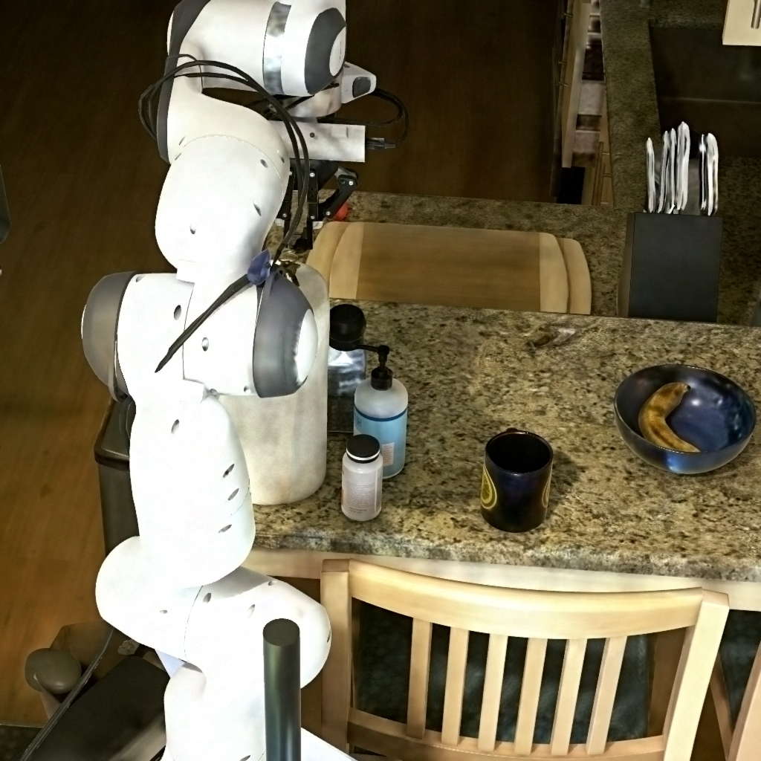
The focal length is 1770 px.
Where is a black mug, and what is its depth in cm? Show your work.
Pixel: (513, 492)
Edges: (510, 532), (521, 430)
Apparent size = √((521 − 510)² + (532 − 430)²) = 103 px
Physical size ≈ 12.7 cm
Depth = focal length × physical size / apparent size = 1770 × 12.7 / 103 = 218.2 cm
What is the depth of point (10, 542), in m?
3.54
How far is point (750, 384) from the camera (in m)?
2.43
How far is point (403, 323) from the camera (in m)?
2.51
